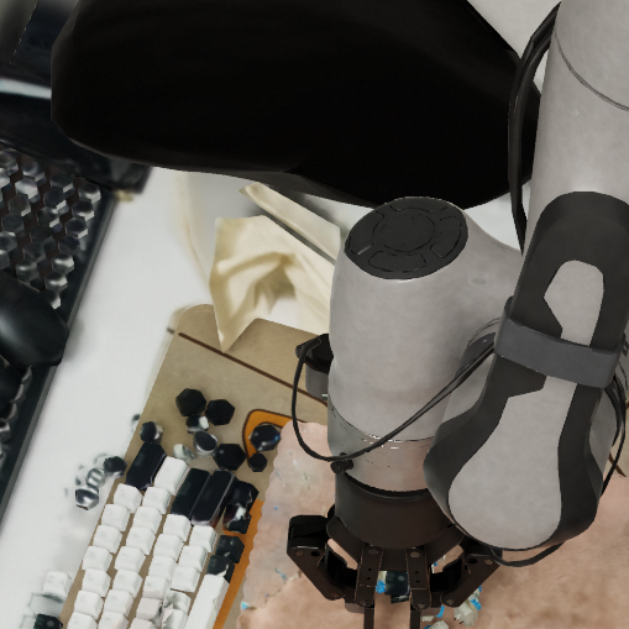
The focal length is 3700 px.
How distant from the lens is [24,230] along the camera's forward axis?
2.617 m

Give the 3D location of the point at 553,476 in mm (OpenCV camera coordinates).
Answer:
(131, 89, 2032)

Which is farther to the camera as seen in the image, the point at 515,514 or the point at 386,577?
the point at 386,577

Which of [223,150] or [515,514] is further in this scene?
[223,150]

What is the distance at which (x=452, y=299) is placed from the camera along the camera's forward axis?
2091 millimetres

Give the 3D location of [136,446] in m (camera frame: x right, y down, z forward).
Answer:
(-0.120, 0.090, 2.506)

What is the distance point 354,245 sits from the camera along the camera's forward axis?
2.103m

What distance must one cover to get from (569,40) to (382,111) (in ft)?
2.175

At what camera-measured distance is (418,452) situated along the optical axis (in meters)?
2.170

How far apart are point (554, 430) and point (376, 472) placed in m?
0.198

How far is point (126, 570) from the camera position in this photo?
2420 millimetres

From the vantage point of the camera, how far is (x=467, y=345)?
2.143 m

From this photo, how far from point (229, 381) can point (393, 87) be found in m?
0.236

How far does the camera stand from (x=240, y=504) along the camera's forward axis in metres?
2.463

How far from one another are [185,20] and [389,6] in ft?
0.563

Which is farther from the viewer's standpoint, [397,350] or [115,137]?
[115,137]

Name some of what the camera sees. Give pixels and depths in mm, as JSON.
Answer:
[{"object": "beige cloth", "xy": [278, 279], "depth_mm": 2564}, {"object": "black mouse", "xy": [6, 328], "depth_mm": 2524}, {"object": "white keycap", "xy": [206, 617], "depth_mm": 2394}]

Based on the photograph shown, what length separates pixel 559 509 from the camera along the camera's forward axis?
204.6cm
